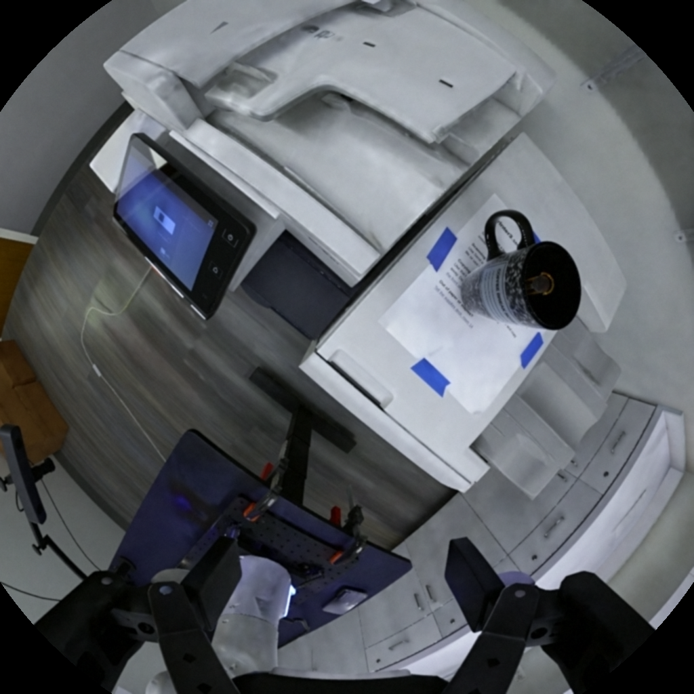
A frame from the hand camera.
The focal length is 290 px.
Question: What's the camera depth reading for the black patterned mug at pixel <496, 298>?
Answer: 26.9 cm.

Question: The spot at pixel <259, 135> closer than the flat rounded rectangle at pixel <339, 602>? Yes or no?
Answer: Yes.

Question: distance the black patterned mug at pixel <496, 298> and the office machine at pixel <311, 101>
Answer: 35.9 cm.

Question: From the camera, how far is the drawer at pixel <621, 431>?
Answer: 80.8 cm.

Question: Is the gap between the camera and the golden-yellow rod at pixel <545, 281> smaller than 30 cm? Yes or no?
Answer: Yes.

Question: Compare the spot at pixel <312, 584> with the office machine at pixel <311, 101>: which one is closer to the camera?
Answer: The office machine at pixel <311, 101>.

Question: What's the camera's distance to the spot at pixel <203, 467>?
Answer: 47.0 cm.

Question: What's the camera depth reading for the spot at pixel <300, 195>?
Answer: 29.3 cm.

